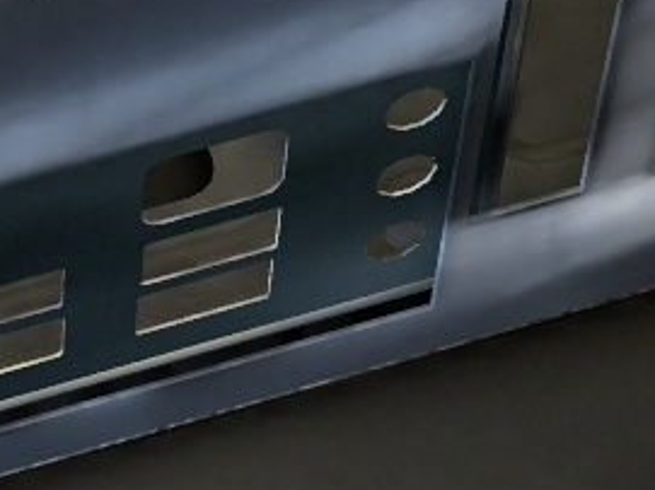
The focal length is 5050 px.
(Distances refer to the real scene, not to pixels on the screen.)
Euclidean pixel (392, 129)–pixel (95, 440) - 5 cm
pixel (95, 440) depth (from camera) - 50 cm
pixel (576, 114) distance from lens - 53 cm
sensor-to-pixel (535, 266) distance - 50 cm
